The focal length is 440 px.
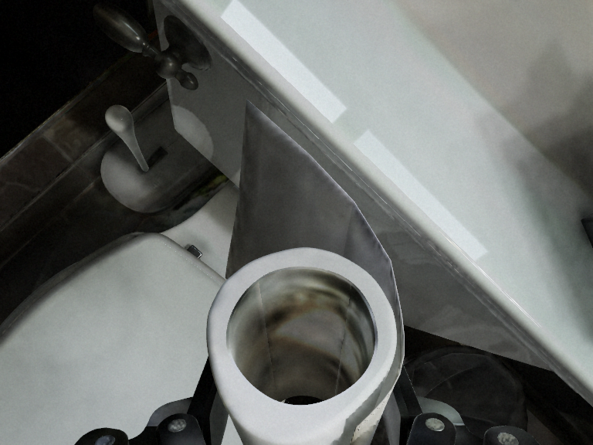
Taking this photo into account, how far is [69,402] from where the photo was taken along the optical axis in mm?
513

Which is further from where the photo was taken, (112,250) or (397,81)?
(112,250)

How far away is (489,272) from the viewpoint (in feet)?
0.77

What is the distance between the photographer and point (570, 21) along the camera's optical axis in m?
0.27

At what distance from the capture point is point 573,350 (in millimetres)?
242

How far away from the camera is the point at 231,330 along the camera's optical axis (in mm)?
122

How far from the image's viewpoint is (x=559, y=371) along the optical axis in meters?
0.27

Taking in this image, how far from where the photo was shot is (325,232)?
0.600ft

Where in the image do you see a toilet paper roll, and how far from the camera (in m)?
(301, 328), 0.163 m

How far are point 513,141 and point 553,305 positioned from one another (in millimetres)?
94

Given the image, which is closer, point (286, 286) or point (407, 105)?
point (286, 286)

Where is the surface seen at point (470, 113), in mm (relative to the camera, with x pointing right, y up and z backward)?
(96, 60, -242)

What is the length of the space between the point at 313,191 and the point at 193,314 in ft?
1.37

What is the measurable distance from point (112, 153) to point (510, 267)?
0.76 meters

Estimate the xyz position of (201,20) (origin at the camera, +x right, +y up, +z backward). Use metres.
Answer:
(-0.047, 0.100, -0.217)

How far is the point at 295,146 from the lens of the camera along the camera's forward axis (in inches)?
7.08

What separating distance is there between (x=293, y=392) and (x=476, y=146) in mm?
163

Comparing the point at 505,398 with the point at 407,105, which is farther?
the point at 505,398
